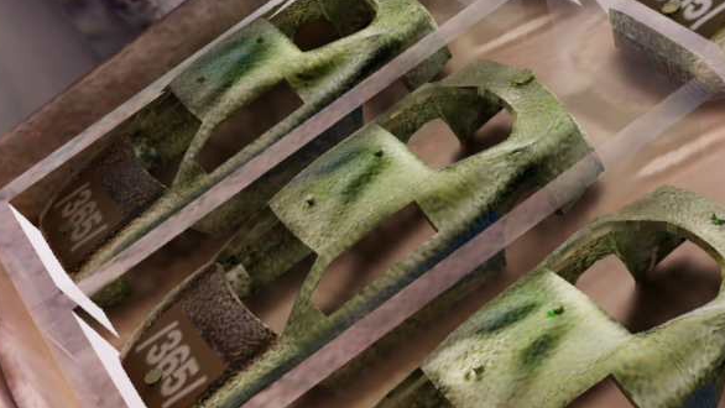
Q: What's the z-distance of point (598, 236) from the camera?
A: 33.8 centimetres from the camera.
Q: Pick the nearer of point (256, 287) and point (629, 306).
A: That would be point (629, 306).
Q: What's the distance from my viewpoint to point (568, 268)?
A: It's about 34.8 centimetres away.
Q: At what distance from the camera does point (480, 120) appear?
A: 42.1 centimetres.
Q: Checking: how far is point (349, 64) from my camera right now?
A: About 43.9 centimetres from the camera.
